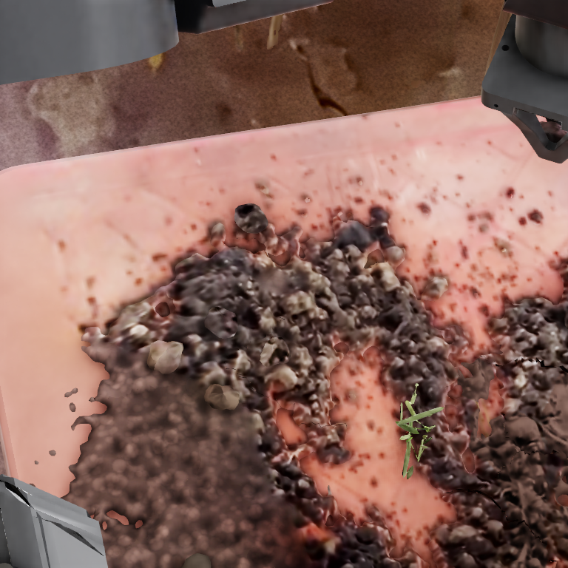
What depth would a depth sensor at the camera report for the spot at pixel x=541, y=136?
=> 123 centimeters
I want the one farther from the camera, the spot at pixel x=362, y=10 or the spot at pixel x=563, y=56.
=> the spot at pixel x=362, y=10
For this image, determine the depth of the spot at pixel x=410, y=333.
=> 124 centimeters
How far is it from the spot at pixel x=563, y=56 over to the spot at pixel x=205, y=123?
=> 100 centimeters
